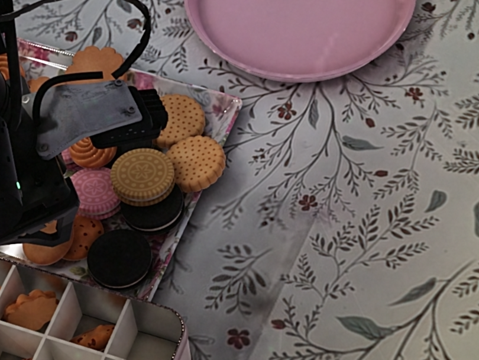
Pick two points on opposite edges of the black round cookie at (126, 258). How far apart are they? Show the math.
Real size ≈ 4.9 cm
Opposite edges: (88, 268), (151, 252)
Size in the image = √((151 − 88)² + (268 − 252)²) = 65 px
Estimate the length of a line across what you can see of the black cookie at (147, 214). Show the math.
Real size ≈ 4.8 cm
Opposite edges: (124, 222), (184, 202)
Size in the image = √((184 − 124)² + (222 − 202)²) = 63 px
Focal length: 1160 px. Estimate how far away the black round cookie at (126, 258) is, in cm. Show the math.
Distance from the camera = focal length × real size / size in the image = 1160 × 4.9 / 65 = 87.4 cm
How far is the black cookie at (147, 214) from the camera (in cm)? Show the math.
Distance from the camera = focal length × real size / size in the image = 1160 × 4.8 / 63 = 88.4 cm
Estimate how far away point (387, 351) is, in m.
0.831
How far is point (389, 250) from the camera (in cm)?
87.8
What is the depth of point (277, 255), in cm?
88.3
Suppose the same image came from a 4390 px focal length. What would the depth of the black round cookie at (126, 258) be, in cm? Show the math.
Distance from the camera = focal length × real size / size in the image = 4390 × 4.9 / 65 = 330.9 cm
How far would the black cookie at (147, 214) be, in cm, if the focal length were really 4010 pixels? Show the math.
Distance from the camera = focal length × real size / size in the image = 4010 × 4.8 / 63 = 305.5 cm
